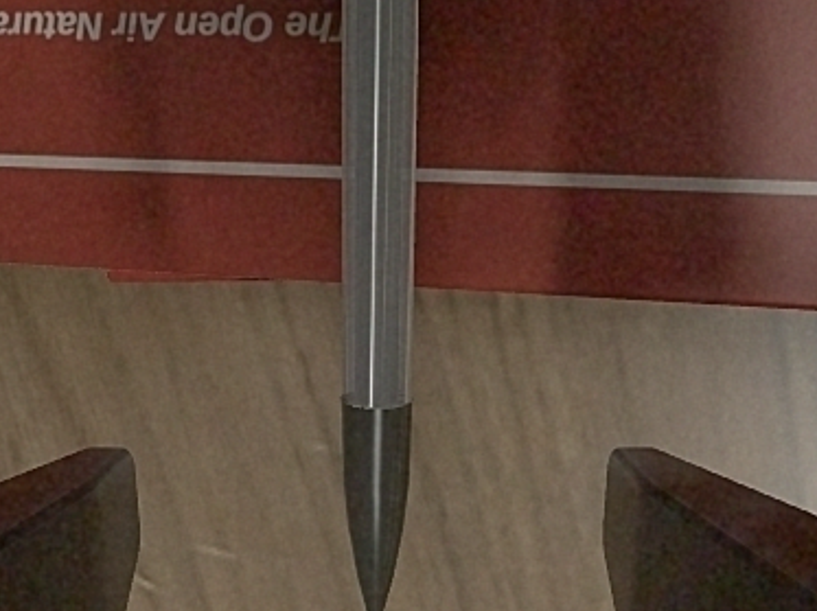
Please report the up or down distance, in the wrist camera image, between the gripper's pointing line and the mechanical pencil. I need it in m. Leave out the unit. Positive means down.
-0.03
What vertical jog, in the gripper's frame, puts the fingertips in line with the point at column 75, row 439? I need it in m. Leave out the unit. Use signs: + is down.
0.03
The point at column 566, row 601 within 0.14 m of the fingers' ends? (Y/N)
Y.
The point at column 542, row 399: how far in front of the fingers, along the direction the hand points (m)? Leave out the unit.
0.07
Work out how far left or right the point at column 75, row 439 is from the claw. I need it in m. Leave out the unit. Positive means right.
-0.05
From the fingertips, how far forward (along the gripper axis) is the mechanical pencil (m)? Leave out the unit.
0.03
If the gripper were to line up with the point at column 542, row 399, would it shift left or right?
right
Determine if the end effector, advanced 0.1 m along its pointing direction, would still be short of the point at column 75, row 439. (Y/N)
N.
